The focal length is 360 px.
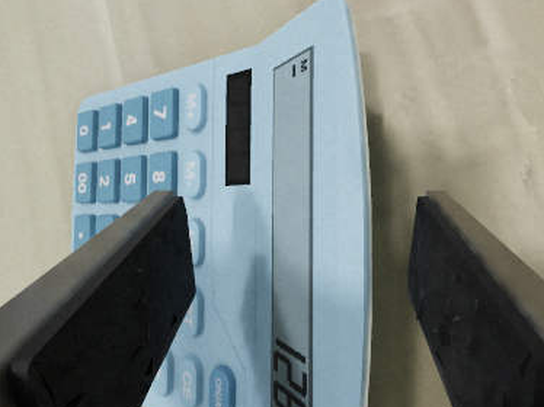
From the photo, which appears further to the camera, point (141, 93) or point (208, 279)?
point (141, 93)

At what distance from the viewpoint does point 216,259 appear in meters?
0.115

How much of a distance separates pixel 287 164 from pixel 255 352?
5.3 centimetres

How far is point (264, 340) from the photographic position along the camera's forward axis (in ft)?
0.327

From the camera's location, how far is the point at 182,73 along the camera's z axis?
0.418 ft

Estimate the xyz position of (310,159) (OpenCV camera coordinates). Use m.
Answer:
(0.009, -0.010, 0.082)

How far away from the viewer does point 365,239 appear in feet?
0.229

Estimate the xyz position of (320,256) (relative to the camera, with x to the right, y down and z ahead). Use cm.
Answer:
(1.1, 1.1, 7.9)

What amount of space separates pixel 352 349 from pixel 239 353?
4.7cm

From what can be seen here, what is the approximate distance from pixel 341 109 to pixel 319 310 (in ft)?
0.142

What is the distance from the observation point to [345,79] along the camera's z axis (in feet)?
0.239

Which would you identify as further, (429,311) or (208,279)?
(208,279)

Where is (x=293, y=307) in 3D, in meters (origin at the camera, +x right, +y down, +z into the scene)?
(0.006, 0.025, 0.088)

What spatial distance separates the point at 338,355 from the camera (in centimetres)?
7.3

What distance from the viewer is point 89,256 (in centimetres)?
5.4

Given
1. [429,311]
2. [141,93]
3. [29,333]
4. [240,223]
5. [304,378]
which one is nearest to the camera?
[29,333]

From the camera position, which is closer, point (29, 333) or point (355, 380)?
point (29, 333)

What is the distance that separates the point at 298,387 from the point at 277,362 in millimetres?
10

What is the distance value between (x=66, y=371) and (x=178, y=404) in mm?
96

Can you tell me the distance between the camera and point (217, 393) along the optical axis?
0.359 feet

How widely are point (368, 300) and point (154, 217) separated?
0.043m

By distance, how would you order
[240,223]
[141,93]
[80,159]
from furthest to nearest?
[80,159], [141,93], [240,223]

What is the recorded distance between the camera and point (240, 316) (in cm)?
10.8
